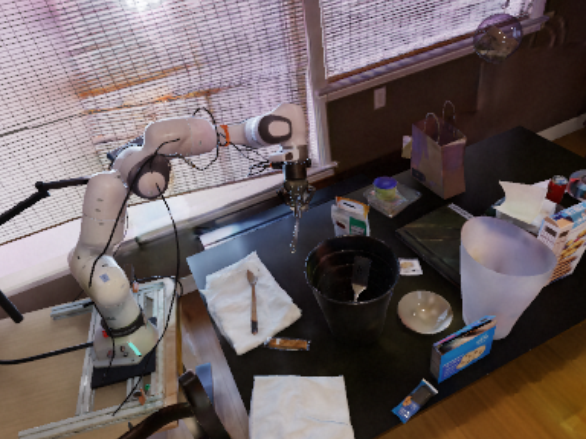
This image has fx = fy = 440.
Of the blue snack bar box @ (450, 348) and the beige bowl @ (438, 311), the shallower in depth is the blue snack bar box.
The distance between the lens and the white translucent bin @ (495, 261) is 1.37m.
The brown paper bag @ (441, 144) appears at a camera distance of 1.91m.
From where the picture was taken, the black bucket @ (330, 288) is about 1.46m away.
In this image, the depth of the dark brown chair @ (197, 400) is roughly 1.07m.
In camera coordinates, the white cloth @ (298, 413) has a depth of 1.22m.
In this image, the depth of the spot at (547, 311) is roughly 1.41m.
